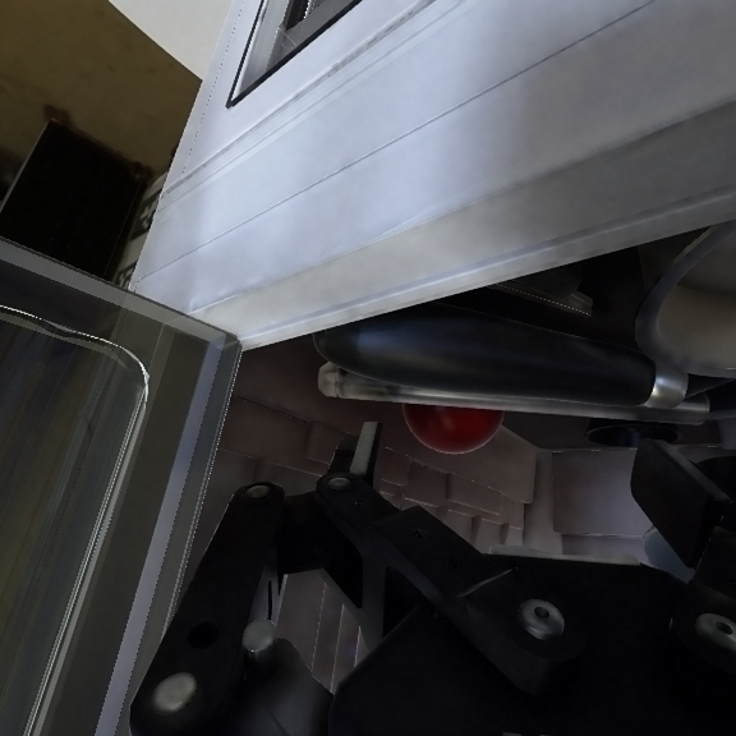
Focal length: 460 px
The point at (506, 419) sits 25.8 centimetres from the camera.
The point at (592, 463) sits 29.7 centimetres from the camera.
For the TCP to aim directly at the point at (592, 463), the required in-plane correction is 8.6 centimetres right and 7.1 centimetres down.
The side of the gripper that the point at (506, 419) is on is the right.
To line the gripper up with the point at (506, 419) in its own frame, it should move 2.2 centimetres right and 2.8 centimetres down.
